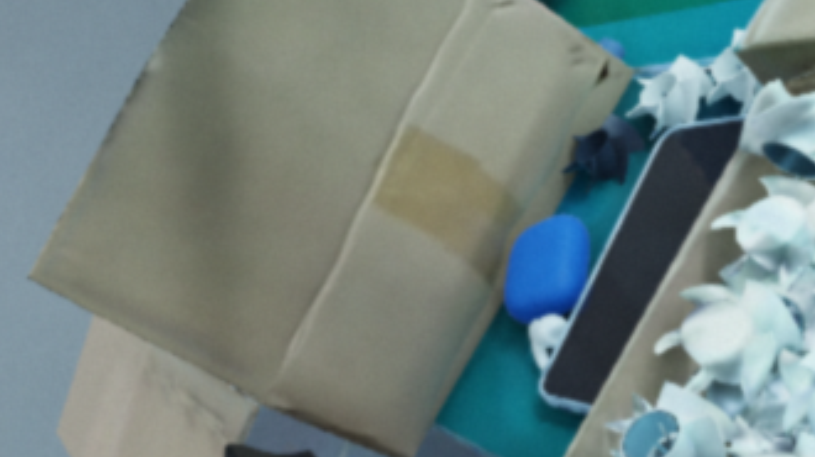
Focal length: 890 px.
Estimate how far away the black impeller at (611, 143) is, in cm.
50.9
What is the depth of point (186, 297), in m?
0.447
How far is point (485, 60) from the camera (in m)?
0.502
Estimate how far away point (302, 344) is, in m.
0.477
